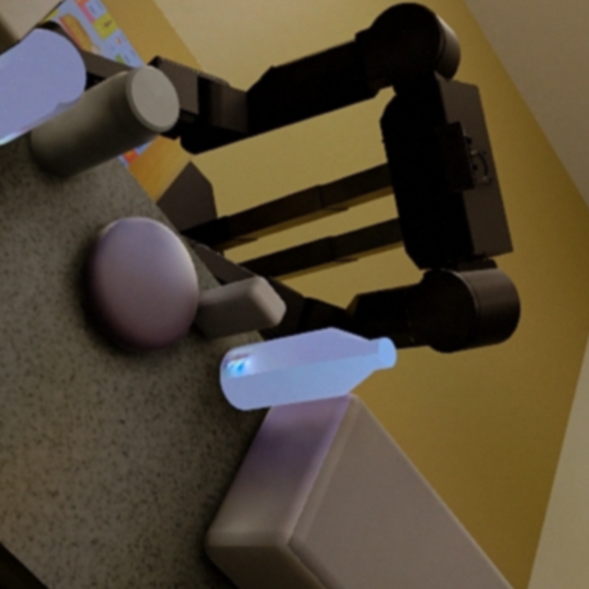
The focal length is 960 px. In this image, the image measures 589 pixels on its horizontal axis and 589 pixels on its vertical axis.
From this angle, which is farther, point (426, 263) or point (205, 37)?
point (205, 37)

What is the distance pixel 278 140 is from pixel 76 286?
190.0 centimetres

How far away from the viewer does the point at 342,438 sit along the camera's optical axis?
3.974 feet

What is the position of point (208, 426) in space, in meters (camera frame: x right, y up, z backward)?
(-0.113, -0.173, -1.260)

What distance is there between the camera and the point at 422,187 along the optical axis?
140.5 centimetres

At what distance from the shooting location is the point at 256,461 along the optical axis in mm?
1255

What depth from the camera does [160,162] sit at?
1864mm

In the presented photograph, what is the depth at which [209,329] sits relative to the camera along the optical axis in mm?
1263

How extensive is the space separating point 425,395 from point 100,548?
90.42 inches

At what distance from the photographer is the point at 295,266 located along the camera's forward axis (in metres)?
1.736

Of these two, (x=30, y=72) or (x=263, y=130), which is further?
(x=263, y=130)

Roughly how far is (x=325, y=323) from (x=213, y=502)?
500mm

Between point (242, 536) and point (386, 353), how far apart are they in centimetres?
27.9

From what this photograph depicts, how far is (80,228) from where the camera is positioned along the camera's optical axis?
1.162 meters

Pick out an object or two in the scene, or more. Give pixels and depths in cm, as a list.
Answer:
- light grey block (228, 308): 121.5 cm
- grey storage tub (369, 536): 121.1 cm
- grey-white canister (152, 97): 103.6 cm
- flask (299, 372): 119.5 cm

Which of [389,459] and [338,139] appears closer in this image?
[389,459]

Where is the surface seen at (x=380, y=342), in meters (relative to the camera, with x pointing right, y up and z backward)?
(0.103, -0.057, -1.154)

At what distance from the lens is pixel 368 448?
1.243 meters
